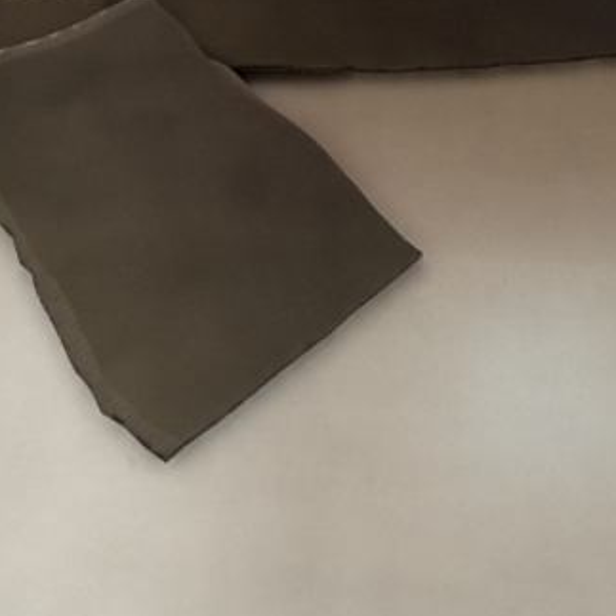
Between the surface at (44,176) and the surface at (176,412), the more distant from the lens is the surface at (44,176).
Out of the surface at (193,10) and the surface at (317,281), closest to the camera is the surface at (317,281).
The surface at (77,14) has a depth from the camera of 0.177 m.
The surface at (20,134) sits 0.148 m from the camera.
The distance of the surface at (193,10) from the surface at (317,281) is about 0.119 m.
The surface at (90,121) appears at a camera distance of 0.151 m.
